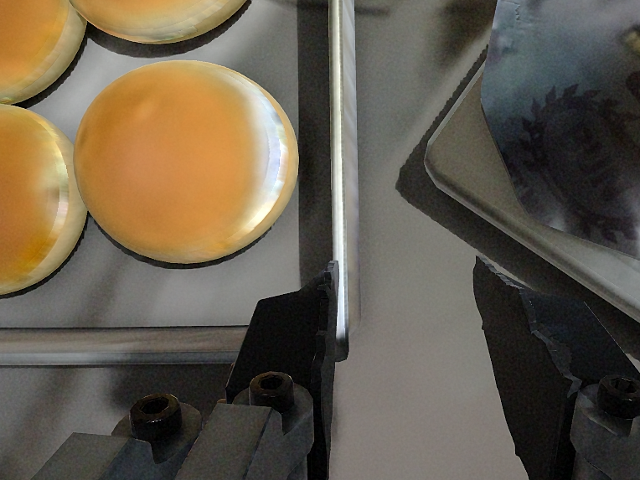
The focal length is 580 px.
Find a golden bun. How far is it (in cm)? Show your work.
Pixel: (186, 142)
Edges: (72, 162), (298, 162)
Span in the image = 298 - 72 = 226 px
Physical span ≈ 11.0 cm
Depth = focal length * physical span / span in the image = 580 * 11.0 / 226 = 28.2 cm
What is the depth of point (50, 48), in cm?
29.6
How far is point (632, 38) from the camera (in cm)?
22.1
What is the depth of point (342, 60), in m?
0.229
